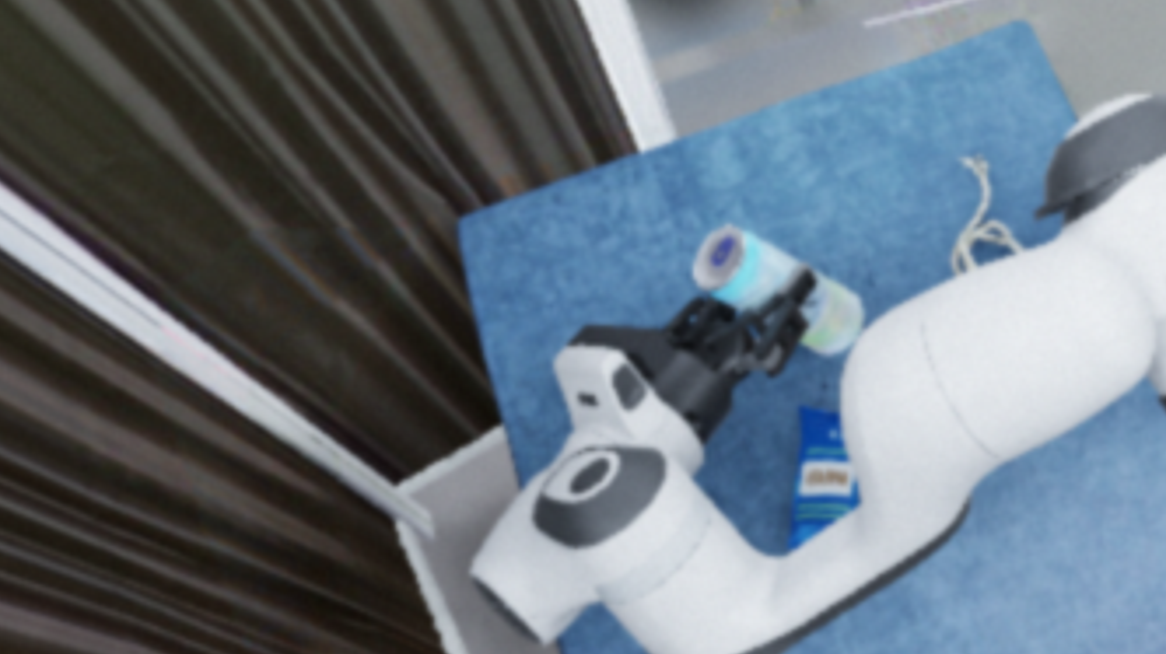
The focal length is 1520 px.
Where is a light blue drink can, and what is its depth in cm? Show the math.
Pixel: (761, 274)
Edges: (700, 246), (775, 289)
Apparent span = √((775 − 700)² + (289 − 246)²) = 86 px
Actual span ≈ 7.1 cm
Depth = focal length × actual span ÷ apparent span = 1520 × 7.1 ÷ 86 = 125.5 cm
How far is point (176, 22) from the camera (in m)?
1.124
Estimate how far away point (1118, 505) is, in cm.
131.8
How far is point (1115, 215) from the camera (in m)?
0.883
